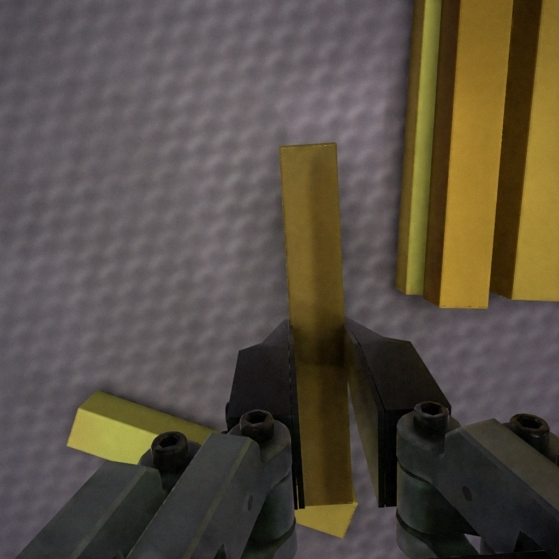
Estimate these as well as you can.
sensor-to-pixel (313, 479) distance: 13 centimetres
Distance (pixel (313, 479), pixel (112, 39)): 16 centimetres
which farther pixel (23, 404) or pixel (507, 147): pixel (23, 404)
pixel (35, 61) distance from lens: 16 centimetres
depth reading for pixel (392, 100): 16 centimetres
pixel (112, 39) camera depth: 16 centimetres
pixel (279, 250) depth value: 17 centimetres
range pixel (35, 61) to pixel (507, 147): 16 centimetres
